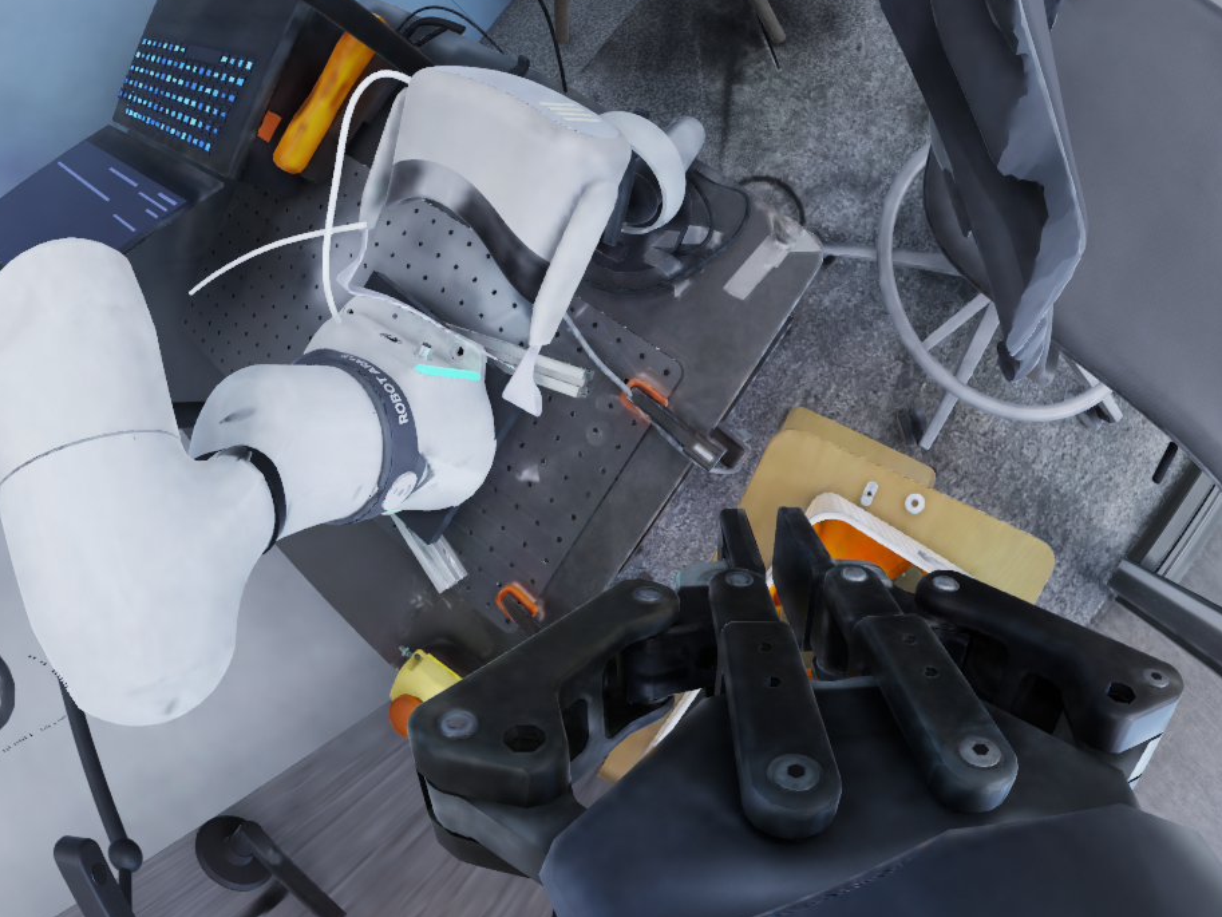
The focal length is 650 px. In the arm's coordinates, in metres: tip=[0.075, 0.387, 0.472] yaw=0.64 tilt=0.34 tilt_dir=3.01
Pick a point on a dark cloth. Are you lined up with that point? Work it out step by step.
Dark cloth: at (1025, 240)
Going straight down, the gripper lands at: (790, 443)
Error right in the picture ≈ 0.121 m
Error up in the picture ≈ 0.119 m
Picture right, in the arm's axes = (cos(yaw), sin(yaw)) = (cos(0.64), sin(0.64)) = (0.802, 0.597)
Picture up, in the arm's axes = (-sin(yaw), cos(yaw)) = (-0.597, 0.802)
Move = error right × picture right + error up × picture up = 0.121 × (0.802, 0.597) + 0.119 × (-0.597, 0.802) = (0.026, 0.168) m
New position = tip + move = (0.075, 0.387) + (0.026, 0.168) = (0.101, 0.555) m
Length of the move = √(0.026² + 0.168²) = 0.170 m
Lined up (within 0.02 m)? 0.170 ≥ 0.02, so no
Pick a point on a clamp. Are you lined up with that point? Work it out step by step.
Clamp: at (708, 449)
Going straight down, the gripper lands at: (790, 443)
Error right in the picture ≈ -0.062 m
Error up in the picture ≈ 0.000 m
Picture right, in the arm's axes = (cos(yaw), sin(yaw)) = (cos(0.64), sin(0.64)) = (0.802, 0.597)
Picture up, in the arm's axes = (-sin(yaw), cos(yaw)) = (-0.597, 0.802)
Move = error right × picture right + error up × picture up = -0.062 × (0.802, 0.597) + 0.000 × (-0.597, 0.802) = (-0.050, -0.037) m
New position = tip + move = (0.075, 0.387) + (-0.050, -0.037) = (0.025, 0.350) m
Length of the move = √((-0.050)² + (-0.037)²) = 0.062 m
Lined up (within 0.02 m)? 0.062 ≥ 0.02, so no
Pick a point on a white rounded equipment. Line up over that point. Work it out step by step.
White rounded equipment: at (533, 208)
Going straight down, the gripper lands at: (790, 443)
Error right in the picture ≈ -0.142 m
Error up in the picture ≈ 0.151 m
Picture right, in the arm's axes = (cos(yaw), sin(yaw)) = (cos(0.64), sin(0.64)) = (0.802, 0.597)
Picture up, in the arm's axes = (-sin(yaw), cos(yaw)) = (-0.597, 0.802)
Move = error right × picture right + error up × picture up = -0.142 × (0.802, 0.597) + 0.151 × (-0.597, 0.802) = (-0.204, 0.036) m
New position = tip + move = (0.075, 0.387) + (-0.204, 0.036) = (-0.129, 0.423) m
Length of the move = √((-0.204)² + 0.036²) = 0.207 m
Already lined up (within 0.02 m)? 0.207 ≥ 0.02, so no
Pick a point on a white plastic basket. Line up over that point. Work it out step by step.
White plastic basket: at (827, 509)
Going straight down, the gripper lands at: (790, 443)
Error right in the picture ≈ 0.031 m
Error up in the picture ≈ -0.040 m
Picture right, in the arm's axes = (cos(yaw), sin(yaw)) = (cos(0.64), sin(0.64)) = (0.802, 0.597)
Picture up, in the arm's axes = (-sin(yaw), cos(yaw)) = (-0.597, 0.802)
Move = error right × picture right + error up × picture up = 0.031 × (0.802, 0.597) + (-0.040) × (-0.597, 0.802) = (0.049, -0.014) m
New position = tip + move = (0.075, 0.387) + (0.049, -0.014) = (0.124, 0.373) m
Length of the move = √(0.049² + (-0.014)²) = 0.051 m
Already lined up (within 0.02 m)? 0.051 ≥ 0.02, so no
